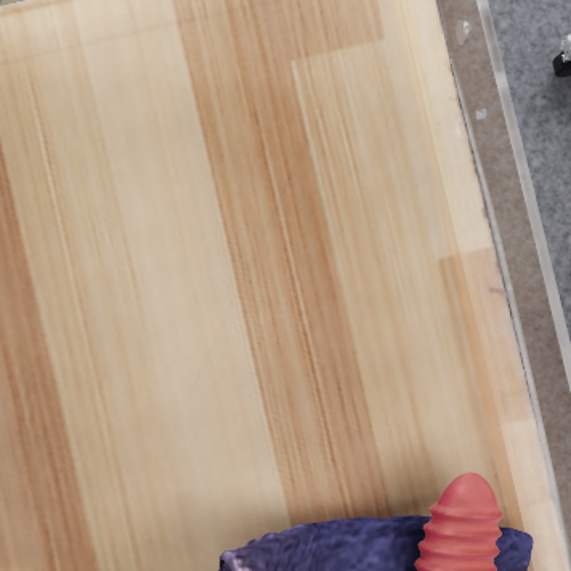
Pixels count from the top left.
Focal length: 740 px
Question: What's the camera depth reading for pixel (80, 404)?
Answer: Around 21.7 centimetres

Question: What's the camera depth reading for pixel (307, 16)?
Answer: Around 23.7 centimetres

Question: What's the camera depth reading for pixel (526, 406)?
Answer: Around 22.5 centimetres

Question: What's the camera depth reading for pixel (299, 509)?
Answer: Around 21.7 centimetres

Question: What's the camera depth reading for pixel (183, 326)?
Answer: Around 22.2 centimetres

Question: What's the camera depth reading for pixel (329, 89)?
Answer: Around 23.5 centimetres

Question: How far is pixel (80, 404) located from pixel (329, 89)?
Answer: Around 12.2 centimetres

